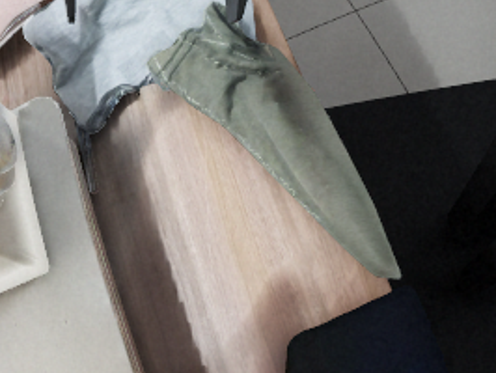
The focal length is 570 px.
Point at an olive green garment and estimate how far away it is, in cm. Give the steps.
Location: (243, 94)
Endpoints: (270, 173), (326, 112)
Size in pixels = √((326 - 270)² + (173 - 112)²) = 83 px
Real size ≈ 6.1 cm
Depth = focal length · real size / size in pixels = 570 · 6.1 / 83 = 41.9 cm
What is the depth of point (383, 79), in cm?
125.4
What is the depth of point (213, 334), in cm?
39.6
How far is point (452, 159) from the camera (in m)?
0.931
